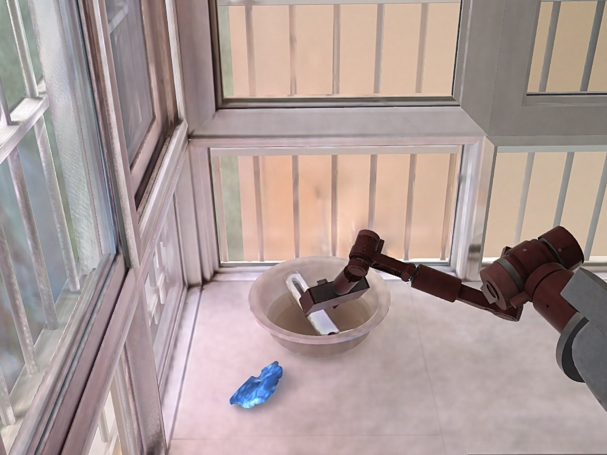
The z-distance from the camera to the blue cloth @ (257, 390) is 1.78 m.
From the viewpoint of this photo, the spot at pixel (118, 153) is 1.22 m away.
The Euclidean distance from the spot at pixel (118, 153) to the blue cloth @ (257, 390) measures 0.79 m.
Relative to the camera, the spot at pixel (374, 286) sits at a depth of 1.99 m.
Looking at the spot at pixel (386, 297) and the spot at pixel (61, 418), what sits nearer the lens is the spot at pixel (61, 418).
